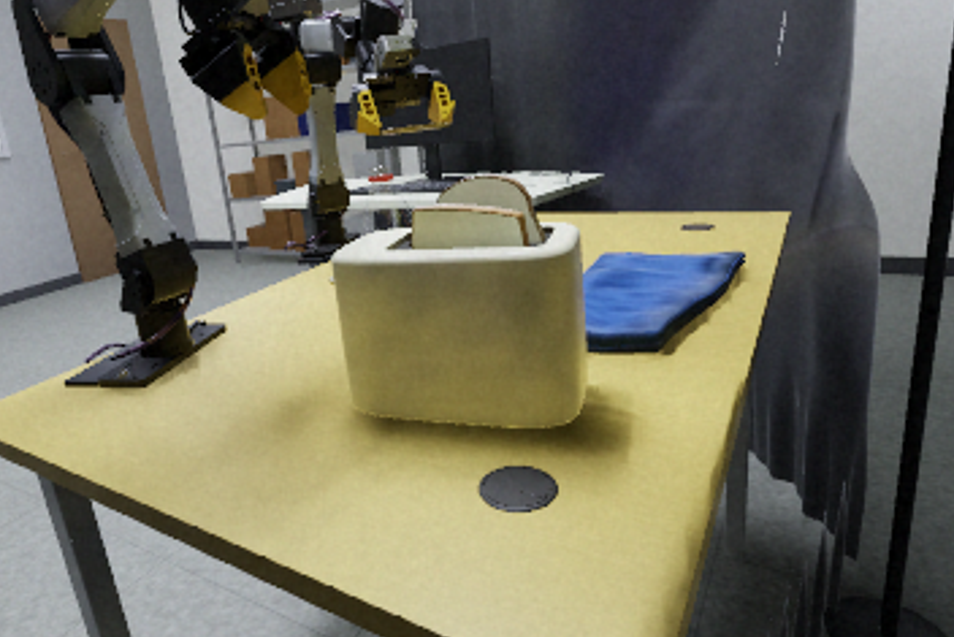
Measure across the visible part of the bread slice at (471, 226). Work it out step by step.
Real size ~ 9.8 cm
Opposite edges: (412, 226), (525, 226)
Size in the image = 525 - 412 = 113 px
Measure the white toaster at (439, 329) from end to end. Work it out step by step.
Real size ~ 21.7 cm
Opposite edges: (342, 333), (585, 323)
Size in the image = sqrt((585 - 342)**2 + (333 - 323)**2) = 243 px
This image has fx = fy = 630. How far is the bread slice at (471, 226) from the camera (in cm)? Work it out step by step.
Depth = focal length * real size / size in the image = 630 * 9.8 / 113 = 54.6 cm
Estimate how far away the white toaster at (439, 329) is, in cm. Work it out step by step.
Depth = focal length * real size / size in the image = 630 * 21.7 / 243 = 56.3 cm
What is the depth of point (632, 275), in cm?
86.9
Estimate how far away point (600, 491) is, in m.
0.467
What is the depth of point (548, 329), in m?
0.517
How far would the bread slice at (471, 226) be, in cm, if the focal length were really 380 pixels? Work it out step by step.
Depth = focal length * real size / size in the image = 380 * 9.8 / 113 = 33.0 cm
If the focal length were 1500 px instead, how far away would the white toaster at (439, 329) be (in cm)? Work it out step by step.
Depth = focal length * real size / size in the image = 1500 * 21.7 / 243 = 134.0 cm
